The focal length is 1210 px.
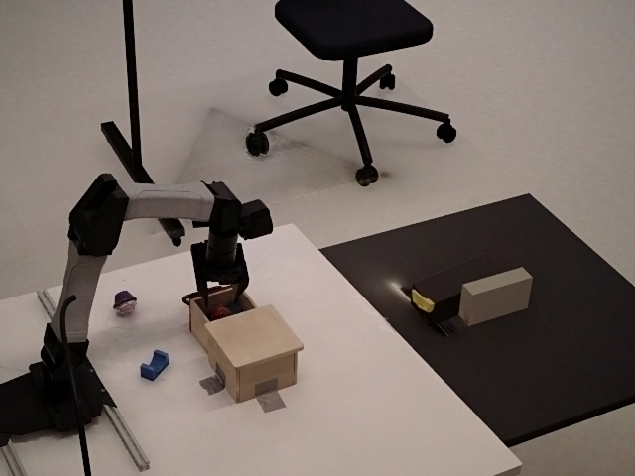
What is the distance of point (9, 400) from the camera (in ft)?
7.678

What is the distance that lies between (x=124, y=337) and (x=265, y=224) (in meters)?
0.430

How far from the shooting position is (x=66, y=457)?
88.83 inches

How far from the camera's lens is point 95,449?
7.465 feet

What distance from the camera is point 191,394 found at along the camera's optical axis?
2.408 meters

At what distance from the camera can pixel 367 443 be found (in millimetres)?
2312

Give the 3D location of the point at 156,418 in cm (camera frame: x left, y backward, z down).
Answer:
(31.2, -234.7, 35.0)

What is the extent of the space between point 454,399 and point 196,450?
0.526 meters

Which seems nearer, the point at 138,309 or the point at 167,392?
the point at 167,392

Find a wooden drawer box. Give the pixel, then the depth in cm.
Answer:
(245, 345), 237.3 cm

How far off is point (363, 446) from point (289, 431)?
146mm

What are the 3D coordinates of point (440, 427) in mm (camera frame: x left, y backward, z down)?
(-238, -2354, 368)

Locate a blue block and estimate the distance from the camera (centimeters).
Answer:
(154, 368), 242.2 centimeters

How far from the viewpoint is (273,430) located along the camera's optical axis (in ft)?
7.650

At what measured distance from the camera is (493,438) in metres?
2.335

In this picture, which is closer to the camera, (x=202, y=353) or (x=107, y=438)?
(x=107, y=438)

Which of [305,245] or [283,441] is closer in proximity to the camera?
[283,441]

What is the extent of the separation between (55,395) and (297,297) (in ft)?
1.974

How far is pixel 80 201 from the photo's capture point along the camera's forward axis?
7.187 feet

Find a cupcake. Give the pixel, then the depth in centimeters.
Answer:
(126,300), 257.1 centimeters
